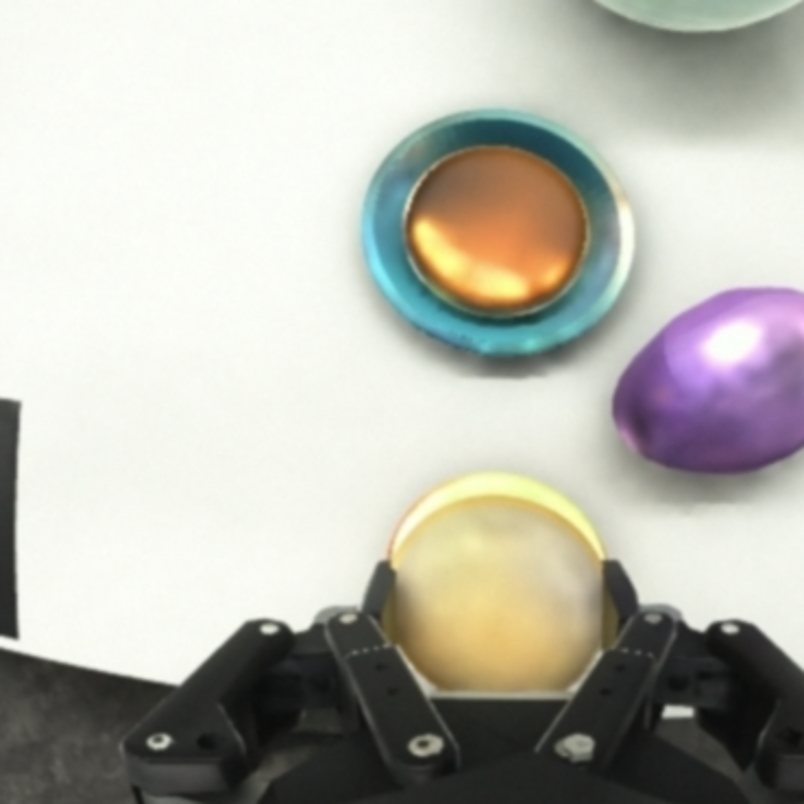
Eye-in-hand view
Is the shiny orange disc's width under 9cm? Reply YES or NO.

YES

